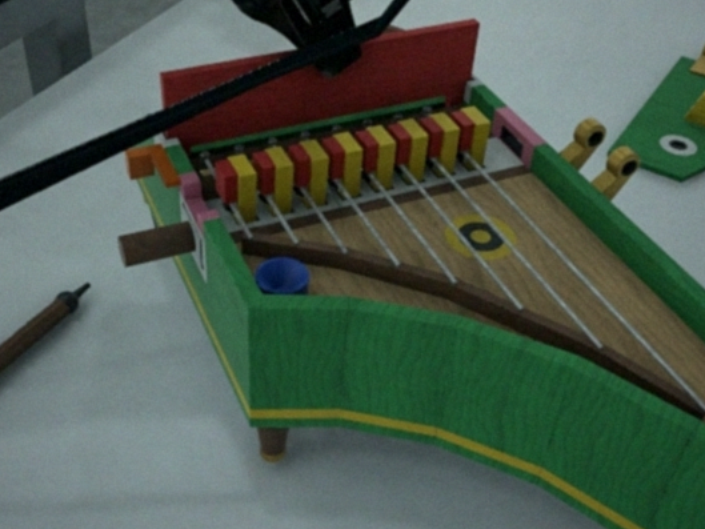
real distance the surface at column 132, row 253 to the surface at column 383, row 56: 6.4 in.
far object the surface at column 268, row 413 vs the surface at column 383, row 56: The surface at column 383, row 56.
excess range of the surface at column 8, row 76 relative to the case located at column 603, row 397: 70.2 in.
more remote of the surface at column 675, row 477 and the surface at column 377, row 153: The surface at column 377, row 153.
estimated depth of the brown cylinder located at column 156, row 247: 15.9 in.
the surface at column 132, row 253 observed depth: 15.7 in.
